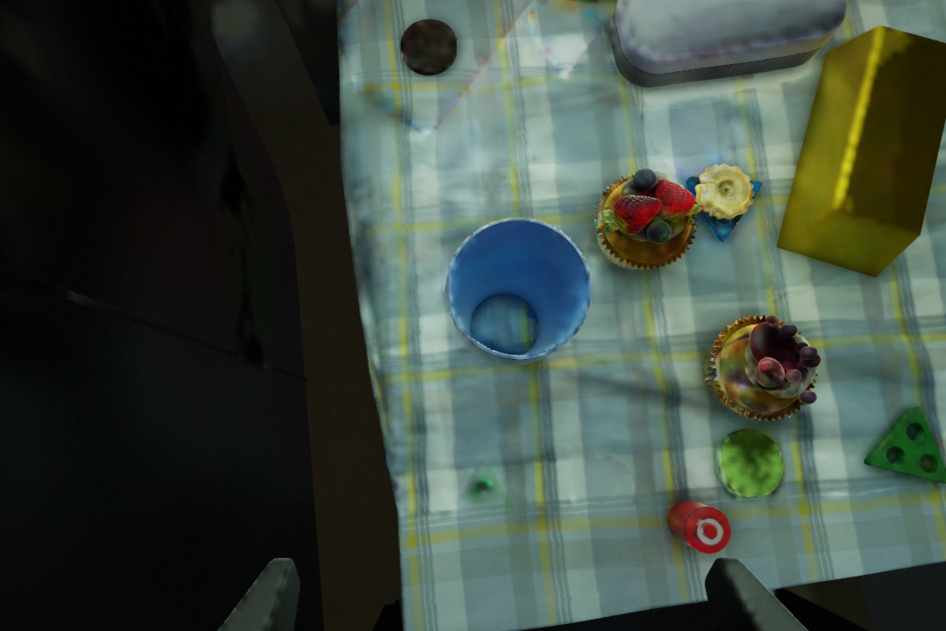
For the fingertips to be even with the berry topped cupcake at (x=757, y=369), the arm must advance 0.18 m.
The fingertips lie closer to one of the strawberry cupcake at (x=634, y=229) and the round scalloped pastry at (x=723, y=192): the strawberry cupcake.
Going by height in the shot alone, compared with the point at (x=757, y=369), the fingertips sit lower.
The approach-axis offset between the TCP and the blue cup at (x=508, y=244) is 0.23 m.
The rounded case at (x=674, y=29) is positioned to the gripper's right.
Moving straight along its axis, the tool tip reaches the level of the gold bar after 0.29 m.
